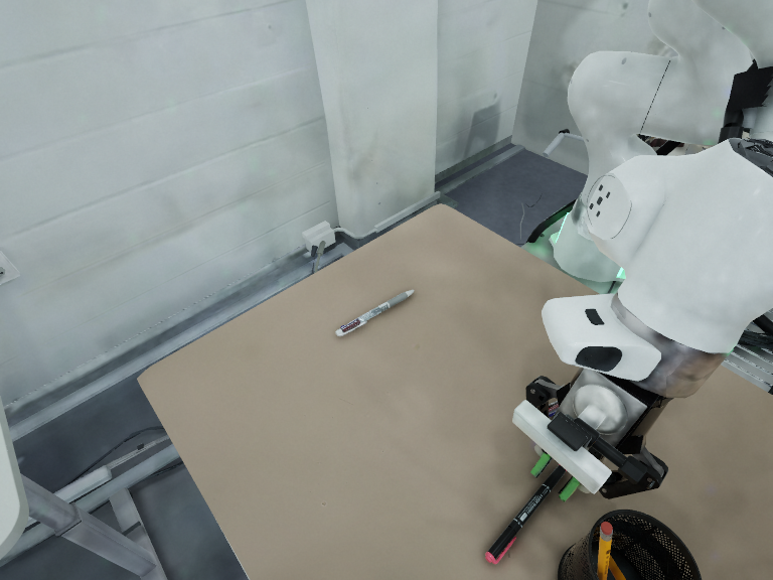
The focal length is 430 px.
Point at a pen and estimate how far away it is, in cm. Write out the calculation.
Location: (402, 296)
Edges: (336, 334), (412, 292)
Size in pixels = sqrt((412 - 336)^2 + (334 - 292)^2) = 87 px
Actual size ≈ 13.9 cm
Depth = focal length * actual size / size in pixels = 430 * 13.9 / 87 = 68.7 cm
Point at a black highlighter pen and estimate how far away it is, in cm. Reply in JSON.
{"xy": [521, 518], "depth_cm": 44.5}
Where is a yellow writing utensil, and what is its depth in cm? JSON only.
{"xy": [605, 536], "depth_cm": 28.9}
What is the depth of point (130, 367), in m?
1.664
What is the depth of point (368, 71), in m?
1.628
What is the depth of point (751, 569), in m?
0.417
